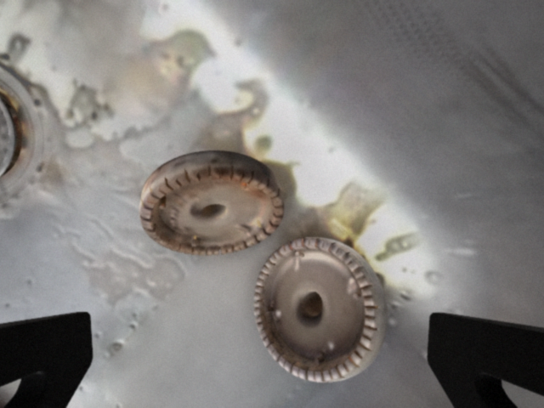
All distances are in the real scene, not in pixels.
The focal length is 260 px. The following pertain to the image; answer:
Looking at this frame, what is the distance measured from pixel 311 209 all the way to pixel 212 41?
0.358 ft

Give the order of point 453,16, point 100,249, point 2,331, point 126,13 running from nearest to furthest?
point 2,331
point 453,16
point 126,13
point 100,249

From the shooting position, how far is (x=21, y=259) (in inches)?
6.18

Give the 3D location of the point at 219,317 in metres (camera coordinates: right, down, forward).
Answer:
(-0.034, 0.073, 0.164)

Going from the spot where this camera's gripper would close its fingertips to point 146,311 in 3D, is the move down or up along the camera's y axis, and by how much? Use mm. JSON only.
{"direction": "down", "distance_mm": 34}

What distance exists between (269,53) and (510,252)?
0.482ft

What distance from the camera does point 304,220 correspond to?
158mm

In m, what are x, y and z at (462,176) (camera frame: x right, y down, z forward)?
(0.082, -0.012, 0.116)

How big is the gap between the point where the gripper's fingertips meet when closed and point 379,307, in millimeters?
68

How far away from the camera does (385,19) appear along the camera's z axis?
0.09 m

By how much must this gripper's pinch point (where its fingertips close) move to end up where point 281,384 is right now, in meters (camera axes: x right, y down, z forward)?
(0.009, 0.082, 0.100)

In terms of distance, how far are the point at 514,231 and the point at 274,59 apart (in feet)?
0.44

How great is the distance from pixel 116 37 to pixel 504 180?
0.645 ft

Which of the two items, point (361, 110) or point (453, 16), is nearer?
point (453, 16)

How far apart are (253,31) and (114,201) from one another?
12.7 cm

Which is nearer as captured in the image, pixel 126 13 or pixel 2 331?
pixel 2 331

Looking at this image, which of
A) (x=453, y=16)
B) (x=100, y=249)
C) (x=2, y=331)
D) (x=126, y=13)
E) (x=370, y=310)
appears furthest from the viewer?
(x=100, y=249)

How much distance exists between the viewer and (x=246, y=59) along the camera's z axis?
0.450ft

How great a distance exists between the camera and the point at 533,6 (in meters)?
0.06

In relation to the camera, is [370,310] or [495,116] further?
[370,310]

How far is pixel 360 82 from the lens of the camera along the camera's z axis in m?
0.12

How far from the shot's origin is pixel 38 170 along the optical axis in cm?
15.3

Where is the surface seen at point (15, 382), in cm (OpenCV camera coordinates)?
(-16.8, 11.7, 15.9)

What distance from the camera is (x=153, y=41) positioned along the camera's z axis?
13.9cm

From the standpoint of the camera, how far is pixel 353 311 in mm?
122

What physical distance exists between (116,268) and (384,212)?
16.9 centimetres

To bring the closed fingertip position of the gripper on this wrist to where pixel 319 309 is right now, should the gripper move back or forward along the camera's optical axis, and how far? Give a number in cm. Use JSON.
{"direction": "forward", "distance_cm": 8.1}
